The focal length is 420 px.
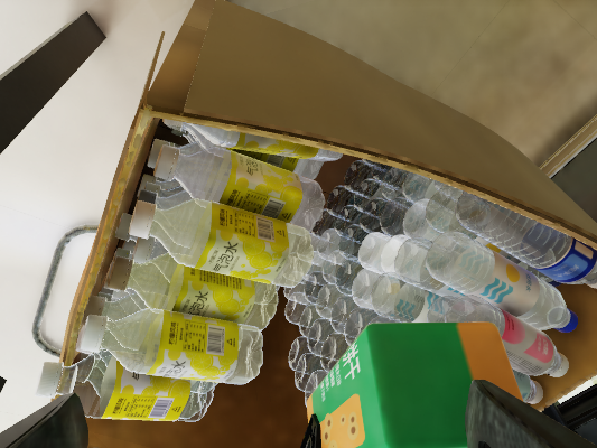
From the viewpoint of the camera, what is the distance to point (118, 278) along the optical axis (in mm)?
389

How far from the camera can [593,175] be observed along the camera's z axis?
0.793 metres

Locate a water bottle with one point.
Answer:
(534, 302)

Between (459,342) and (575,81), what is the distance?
31.82 inches

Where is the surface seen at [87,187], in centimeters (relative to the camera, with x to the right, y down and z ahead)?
(-40.6, -7.0, 79.8)

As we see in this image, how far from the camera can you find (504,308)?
1.658ft

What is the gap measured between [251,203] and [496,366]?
0.948 feet

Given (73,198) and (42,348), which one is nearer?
(73,198)

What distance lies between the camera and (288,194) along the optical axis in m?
0.411

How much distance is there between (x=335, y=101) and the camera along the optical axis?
340 mm

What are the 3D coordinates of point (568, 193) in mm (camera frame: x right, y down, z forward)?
(511, -58, 814)

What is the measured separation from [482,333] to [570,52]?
2.537ft

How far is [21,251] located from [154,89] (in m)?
0.786

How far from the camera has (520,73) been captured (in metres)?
0.747

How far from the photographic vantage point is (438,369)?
0.147 m

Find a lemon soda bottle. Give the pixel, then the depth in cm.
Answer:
(221, 344), 40.4 cm

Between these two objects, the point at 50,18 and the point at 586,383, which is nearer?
the point at 50,18

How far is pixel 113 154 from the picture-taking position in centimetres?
76.1

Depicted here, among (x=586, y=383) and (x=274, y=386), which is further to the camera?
(x=586, y=383)
